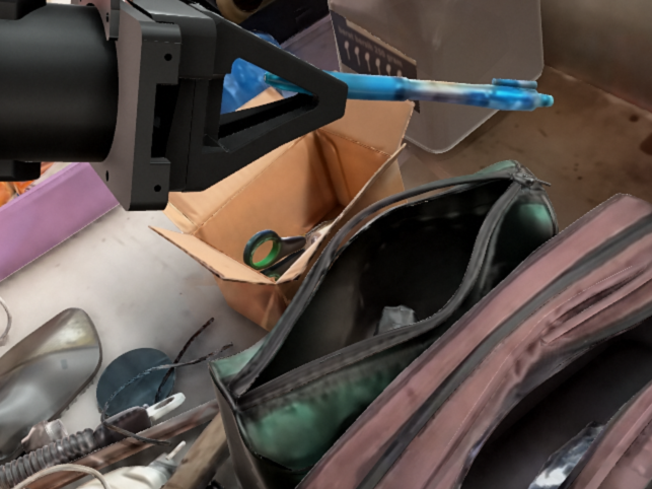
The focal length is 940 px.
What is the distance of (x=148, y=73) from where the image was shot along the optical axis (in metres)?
0.31

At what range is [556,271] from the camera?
49.5 cm

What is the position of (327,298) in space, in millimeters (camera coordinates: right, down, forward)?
(1, 33, 577)

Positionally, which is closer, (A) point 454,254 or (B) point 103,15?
(B) point 103,15

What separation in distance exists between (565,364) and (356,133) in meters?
0.28

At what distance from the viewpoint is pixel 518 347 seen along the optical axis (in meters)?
0.47

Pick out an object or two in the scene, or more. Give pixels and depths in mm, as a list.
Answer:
- blue pen (387, 88): 404 mm

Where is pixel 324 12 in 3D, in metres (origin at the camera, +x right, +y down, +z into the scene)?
(-0.001, -0.229, 0.932)

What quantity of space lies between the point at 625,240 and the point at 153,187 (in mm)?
283

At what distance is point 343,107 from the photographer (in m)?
0.39

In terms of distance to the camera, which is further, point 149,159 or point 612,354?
point 612,354

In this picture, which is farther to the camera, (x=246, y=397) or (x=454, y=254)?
(x=454, y=254)

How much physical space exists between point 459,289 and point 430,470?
107mm

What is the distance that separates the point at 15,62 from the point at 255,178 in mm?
379

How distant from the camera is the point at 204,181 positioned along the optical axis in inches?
14.08

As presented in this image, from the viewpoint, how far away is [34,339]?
0.72m

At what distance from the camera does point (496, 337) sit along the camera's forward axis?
472 mm

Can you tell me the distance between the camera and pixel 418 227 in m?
0.58
